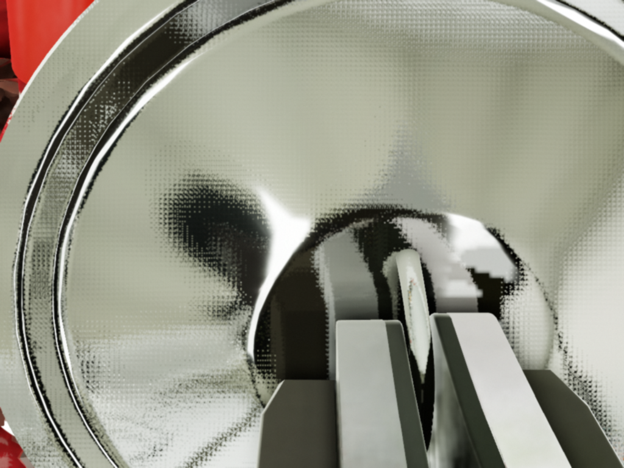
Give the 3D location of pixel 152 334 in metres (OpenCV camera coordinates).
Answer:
(-0.018, 0.012, 0.079)

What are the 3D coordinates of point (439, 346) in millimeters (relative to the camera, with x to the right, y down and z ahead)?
(13, 11, 67)

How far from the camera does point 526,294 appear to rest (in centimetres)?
7.6

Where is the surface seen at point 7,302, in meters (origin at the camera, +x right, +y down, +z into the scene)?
(-0.034, 0.008, 0.077)

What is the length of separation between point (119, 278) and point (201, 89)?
2.4 cm

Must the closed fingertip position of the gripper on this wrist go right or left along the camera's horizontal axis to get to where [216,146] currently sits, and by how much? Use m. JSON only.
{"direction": "left", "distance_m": 0.021}

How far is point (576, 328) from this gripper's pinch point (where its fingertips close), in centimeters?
2.0

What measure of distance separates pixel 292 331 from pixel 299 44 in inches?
1.22

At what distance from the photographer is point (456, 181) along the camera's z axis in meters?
0.071

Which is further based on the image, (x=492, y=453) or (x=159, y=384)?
(x=159, y=384)

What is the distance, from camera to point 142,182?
0.073 m

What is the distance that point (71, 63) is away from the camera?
6.7cm

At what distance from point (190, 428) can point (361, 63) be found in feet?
0.158

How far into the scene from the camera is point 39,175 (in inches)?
2.81

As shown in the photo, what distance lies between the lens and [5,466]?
17.6cm

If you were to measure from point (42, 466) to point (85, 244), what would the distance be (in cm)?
3.1

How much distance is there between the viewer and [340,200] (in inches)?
2.81

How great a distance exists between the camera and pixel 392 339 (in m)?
0.068

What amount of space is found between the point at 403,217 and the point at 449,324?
12 millimetres

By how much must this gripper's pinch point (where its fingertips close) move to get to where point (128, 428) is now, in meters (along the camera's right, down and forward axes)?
(-0.034, 0.009, 0.008)

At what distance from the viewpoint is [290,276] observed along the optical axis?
0.242 feet
